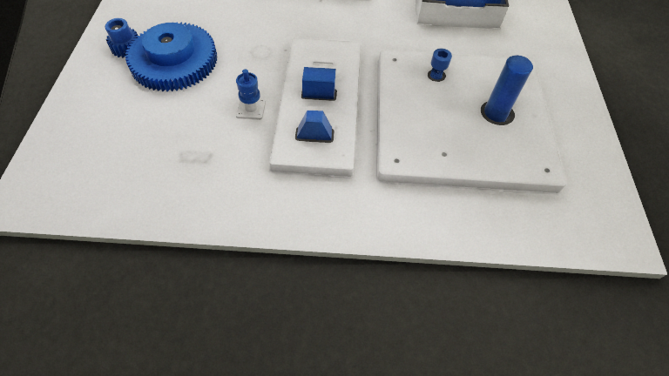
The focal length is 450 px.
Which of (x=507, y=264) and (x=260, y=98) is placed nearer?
(x=507, y=264)

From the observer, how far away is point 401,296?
0.794 ft

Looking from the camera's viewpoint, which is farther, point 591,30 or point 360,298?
point 591,30

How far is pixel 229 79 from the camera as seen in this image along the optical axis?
1.049 feet

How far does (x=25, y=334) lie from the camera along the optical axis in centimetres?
22.7

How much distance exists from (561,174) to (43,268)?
301mm

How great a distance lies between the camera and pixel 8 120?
0.303 meters

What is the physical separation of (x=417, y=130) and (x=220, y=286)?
0.151 metres

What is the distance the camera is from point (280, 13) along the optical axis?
362mm

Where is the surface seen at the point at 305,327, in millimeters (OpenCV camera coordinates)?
(-15, 72, 232)

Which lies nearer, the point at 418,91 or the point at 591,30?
the point at 418,91

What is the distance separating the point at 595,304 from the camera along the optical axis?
0.242m

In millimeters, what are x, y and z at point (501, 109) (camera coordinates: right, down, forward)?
(105, -50, 284)

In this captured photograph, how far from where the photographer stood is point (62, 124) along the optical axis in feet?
0.964

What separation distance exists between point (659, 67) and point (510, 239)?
215 millimetres

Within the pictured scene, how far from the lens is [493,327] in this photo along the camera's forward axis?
9.21 inches

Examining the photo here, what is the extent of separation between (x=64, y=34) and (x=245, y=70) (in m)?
0.181
